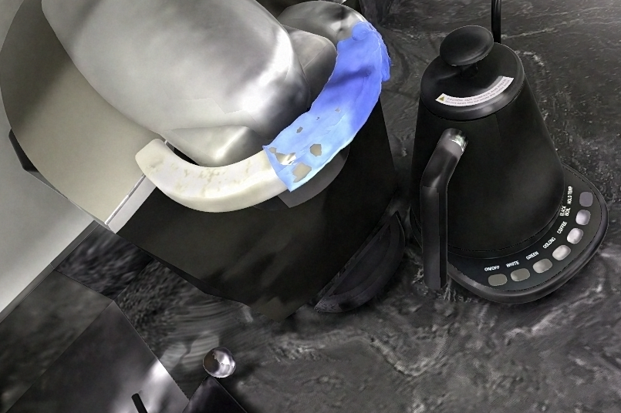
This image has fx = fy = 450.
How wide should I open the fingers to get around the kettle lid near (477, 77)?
5.9 cm
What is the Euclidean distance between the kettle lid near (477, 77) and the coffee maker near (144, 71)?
22.5 cm
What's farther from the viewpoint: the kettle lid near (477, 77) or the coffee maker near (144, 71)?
The kettle lid
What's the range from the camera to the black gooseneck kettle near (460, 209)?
39.0 cm
